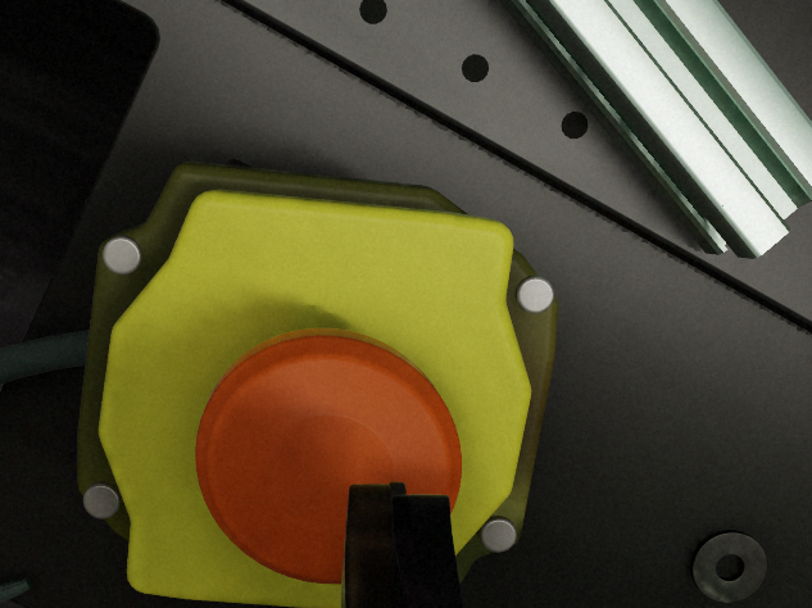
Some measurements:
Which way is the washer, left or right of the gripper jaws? Right
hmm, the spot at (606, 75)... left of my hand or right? Right
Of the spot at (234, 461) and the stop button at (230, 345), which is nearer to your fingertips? The spot at (234, 461)
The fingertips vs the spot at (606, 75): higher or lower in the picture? Lower
